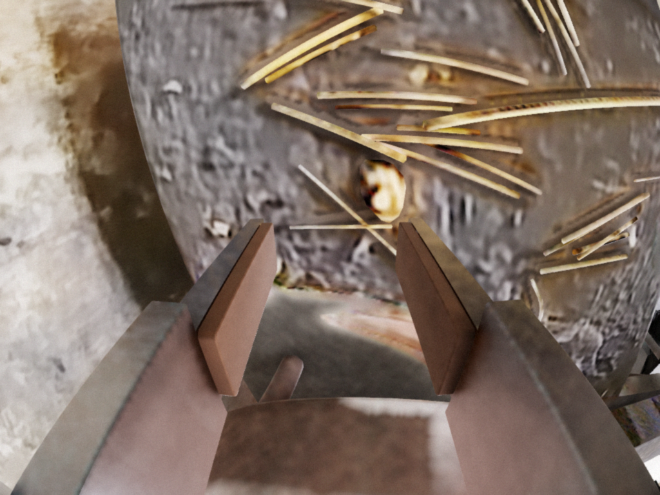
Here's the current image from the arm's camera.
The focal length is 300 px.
(1) between the thin wooden stick at (350, 22) and the thin wooden sticks at (494, 185) which is further from camera
Solution: The farther one is the thin wooden sticks.
(2) depth of the point at (302, 168)
Give it in cm.
Solution: The point at (302, 168) sits about 16.2 centimeters away.
(3) quick check: the point at (268, 448) or the point at (403, 157) closer to cam?
Solution: That's the point at (268, 448).
(4) Would you say the point at (448, 481) lies more than 20 centimeters from where the camera is? (yes/no)
Solution: No.
(5) Depth to the point at (265, 443), please. Give it in cm.
Solution: It's 11.8 centimeters away.
